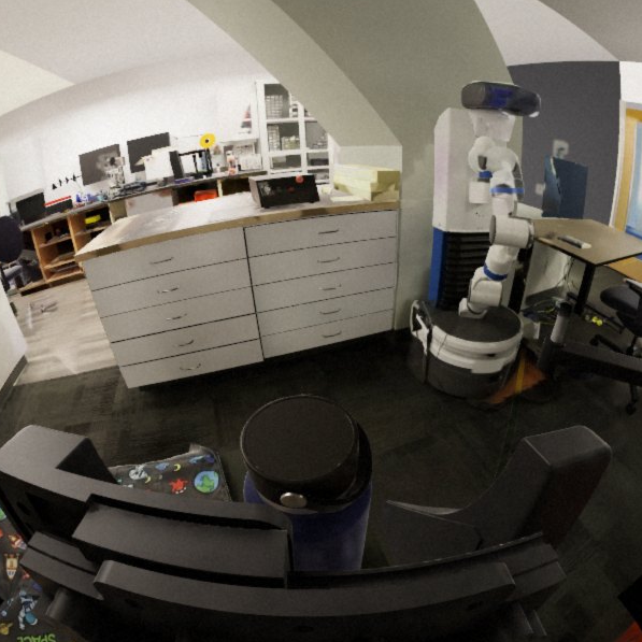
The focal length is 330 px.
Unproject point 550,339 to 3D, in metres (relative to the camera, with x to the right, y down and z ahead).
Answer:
(0.232, 0.019, 0.277)

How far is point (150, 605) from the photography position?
2.3cm

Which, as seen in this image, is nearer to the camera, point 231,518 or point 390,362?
point 231,518

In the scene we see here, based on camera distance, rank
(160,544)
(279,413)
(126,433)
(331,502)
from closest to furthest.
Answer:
(160,544) < (331,502) < (279,413) < (126,433)

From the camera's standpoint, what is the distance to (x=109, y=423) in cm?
144.4

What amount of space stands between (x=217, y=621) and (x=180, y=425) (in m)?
1.662

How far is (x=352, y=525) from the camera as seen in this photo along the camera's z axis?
17.9 cm

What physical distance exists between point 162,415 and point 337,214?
4.400 ft

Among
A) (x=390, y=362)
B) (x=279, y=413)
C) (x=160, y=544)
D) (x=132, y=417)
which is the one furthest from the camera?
(x=390, y=362)

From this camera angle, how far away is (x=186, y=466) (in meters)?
0.414

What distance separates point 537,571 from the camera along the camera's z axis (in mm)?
29

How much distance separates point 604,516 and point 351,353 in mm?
1610

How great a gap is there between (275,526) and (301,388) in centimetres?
168.2

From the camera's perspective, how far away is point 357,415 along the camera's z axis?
1.497 meters

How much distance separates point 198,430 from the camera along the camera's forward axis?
56.46 inches

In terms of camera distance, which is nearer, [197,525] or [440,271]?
[197,525]

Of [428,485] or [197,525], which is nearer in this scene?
[197,525]

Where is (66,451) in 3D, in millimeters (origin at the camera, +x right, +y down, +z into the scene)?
(-46, 24, 43)

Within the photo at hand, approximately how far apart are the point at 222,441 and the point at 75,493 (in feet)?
4.927

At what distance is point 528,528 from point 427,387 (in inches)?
66.53

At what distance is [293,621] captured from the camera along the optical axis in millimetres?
24

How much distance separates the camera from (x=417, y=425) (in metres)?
1.413

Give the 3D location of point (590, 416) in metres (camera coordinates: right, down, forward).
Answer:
(1.422, 0.507, 1.268)
